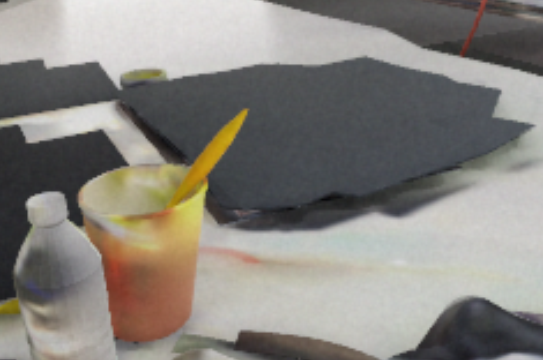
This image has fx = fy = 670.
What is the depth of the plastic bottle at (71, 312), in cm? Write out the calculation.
Physical size ≈ 6.4 cm
Endpoints: (23, 321), (108, 306)
Apparent size = √((108 − 23)² + (321 − 306)²) = 86 px
Distance from the camera = focal length × physical size / apparent size = 670 × 6.4 / 86 = 49.9 cm
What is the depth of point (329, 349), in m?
0.572
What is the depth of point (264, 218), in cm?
81.9
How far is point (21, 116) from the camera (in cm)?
129.8
